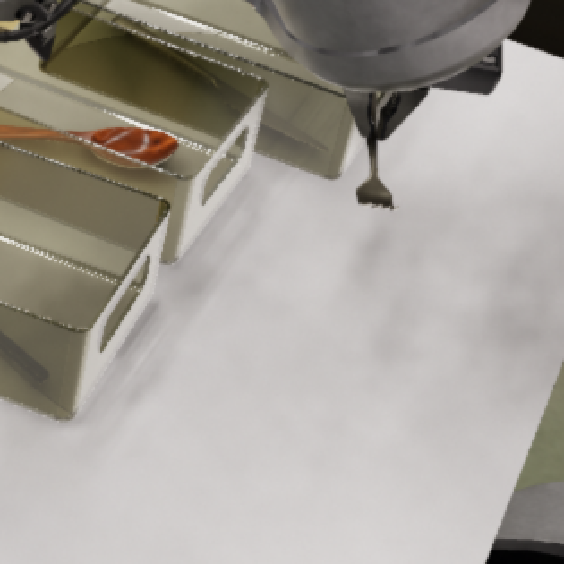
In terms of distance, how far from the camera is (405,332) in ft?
4.143

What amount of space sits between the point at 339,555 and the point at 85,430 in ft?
0.569

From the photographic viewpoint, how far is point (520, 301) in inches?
51.72

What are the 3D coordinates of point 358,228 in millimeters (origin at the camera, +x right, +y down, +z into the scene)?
(56, -39, 1348)

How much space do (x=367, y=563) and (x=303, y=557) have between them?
0.039 metres

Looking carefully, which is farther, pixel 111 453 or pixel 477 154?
pixel 477 154

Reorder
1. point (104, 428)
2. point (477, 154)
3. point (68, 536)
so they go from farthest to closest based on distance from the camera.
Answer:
point (477, 154), point (104, 428), point (68, 536)

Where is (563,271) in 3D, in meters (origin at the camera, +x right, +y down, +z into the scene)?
(0.205, -0.008, 1.352)

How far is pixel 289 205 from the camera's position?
1.354 meters

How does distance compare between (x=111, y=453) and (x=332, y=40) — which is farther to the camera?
(x=111, y=453)

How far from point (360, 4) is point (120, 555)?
476 millimetres

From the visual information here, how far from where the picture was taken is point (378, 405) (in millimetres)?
1198

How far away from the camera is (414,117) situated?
147.9 centimetres

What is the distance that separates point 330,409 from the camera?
3.890 feet

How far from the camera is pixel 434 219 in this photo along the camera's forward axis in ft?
4.508

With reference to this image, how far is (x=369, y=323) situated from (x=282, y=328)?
64 mm

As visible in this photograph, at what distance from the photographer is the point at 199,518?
108.6 centimetres
